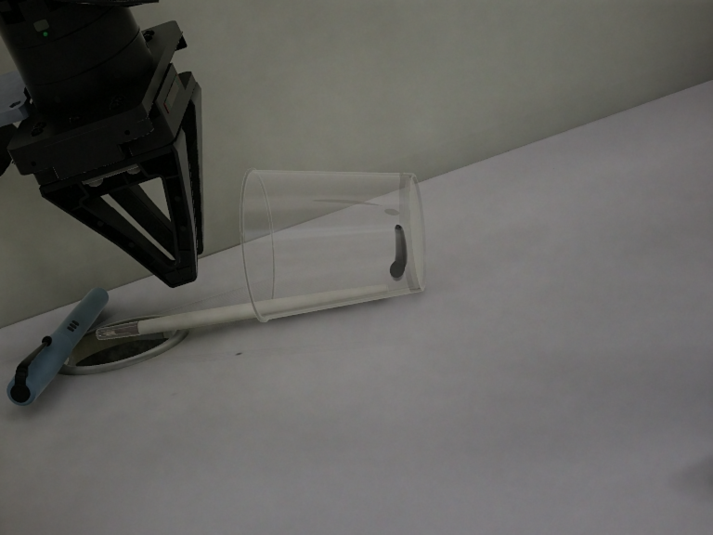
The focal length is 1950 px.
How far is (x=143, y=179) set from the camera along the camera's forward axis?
0.88 m

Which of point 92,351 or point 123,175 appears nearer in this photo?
point 123,175

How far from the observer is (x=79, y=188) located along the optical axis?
88.7cm

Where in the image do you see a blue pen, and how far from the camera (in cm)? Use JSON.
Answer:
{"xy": [81, 325], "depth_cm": 93.9}

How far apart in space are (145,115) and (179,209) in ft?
0.23

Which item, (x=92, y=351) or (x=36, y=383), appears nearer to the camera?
(x=36, y=383)

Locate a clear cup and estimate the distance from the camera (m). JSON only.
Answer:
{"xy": [296, 220], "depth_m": 0.875}

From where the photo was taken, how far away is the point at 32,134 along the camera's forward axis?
0.84 metres

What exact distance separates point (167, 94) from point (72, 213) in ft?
0.23

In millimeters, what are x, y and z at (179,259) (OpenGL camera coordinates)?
(-82, 4, -901)

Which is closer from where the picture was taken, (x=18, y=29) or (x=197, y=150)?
(x=18, y=29)

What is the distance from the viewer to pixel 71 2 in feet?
2.66

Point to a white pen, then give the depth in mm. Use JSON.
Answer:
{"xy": [169, 324], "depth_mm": 920}

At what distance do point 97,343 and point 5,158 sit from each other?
0.11 meters

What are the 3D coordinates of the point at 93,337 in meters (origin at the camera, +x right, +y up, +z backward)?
(-0.129, -0.034, -0.956)

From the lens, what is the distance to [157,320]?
922mm

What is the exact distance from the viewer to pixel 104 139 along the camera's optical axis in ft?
2.74

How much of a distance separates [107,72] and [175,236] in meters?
0.09

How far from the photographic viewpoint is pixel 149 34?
2.961 ft

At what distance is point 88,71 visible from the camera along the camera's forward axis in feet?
2.77
